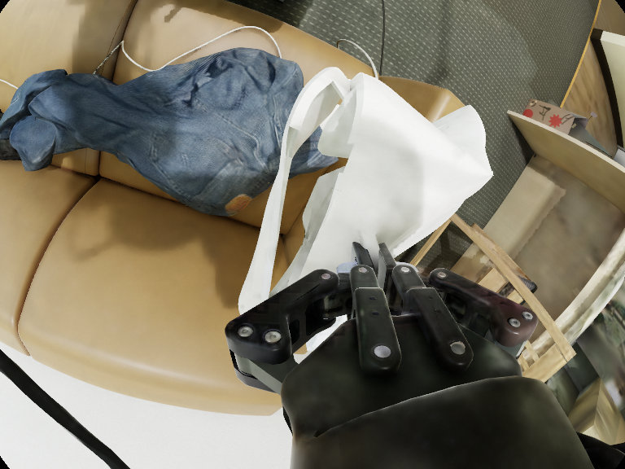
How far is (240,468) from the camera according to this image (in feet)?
1.308

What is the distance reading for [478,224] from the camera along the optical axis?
1.524 metres

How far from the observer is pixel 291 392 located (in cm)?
6.5

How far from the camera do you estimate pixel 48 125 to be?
34.8cm

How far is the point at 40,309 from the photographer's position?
0.951 ft

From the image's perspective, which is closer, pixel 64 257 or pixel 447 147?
pixel 447 147

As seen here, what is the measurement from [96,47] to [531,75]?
190.5 cm

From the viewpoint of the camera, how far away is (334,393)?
0.208 ft

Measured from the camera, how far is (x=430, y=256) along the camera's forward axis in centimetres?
159.9

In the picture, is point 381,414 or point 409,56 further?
point 409,56

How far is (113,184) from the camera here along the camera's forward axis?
0.568m

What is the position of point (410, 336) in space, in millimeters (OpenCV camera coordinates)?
(35, 36, 84)

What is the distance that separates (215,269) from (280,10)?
892mm

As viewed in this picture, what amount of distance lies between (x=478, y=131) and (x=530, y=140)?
1603 mm

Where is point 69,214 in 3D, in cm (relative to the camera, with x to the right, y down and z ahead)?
(-55.5, -4.6, 42.2)

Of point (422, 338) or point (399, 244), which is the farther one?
point (399, 244)

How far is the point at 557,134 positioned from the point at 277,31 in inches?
50.17
